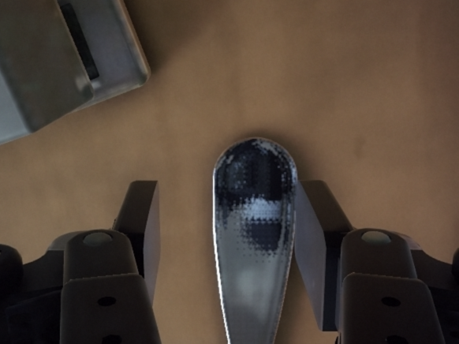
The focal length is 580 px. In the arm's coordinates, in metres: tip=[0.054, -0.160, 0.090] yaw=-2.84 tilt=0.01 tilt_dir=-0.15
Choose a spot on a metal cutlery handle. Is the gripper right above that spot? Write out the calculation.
Metal cutlery handle: pixel (253, 278)
Going straight down, the gripper lands at: (225, 182)
Error right in the image ≈ 0.009 m
Error up in the image ≈ -0.031 m
Image right, in the arm's axes = (cos(yaw), sin(yaw)) = (cos(-2.84), sin(-2.84)) = (-0.955, -0.297)
Image up, in the arm's axes = (-sin(yaw), cos(yaw)) = (0.297, -0.955)
Move = error right × image right + error up × image up = 0.009 × (-0.955, -0.297) + (-0.031) × (0.297, -0.955) = (-0.018, 0.027) m
Target = tip + move = (0.054, -0.160) + (-0.018, 0.027) = (0.036, -0.133) m
Distance to move = √((-0.018)² + 0.027²) = 0.032 m
Lined up (within 0.02 m)? 0.032 ≥ 0.02, so no
